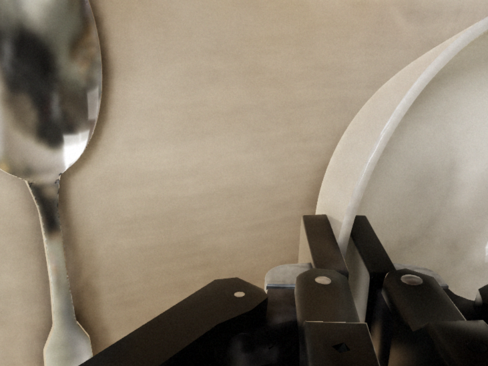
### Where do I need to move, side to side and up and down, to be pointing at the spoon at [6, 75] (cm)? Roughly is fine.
left 9; up 5

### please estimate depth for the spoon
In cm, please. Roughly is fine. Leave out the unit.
16

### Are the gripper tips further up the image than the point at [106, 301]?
yes

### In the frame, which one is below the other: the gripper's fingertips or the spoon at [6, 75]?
the gripper's fingertips

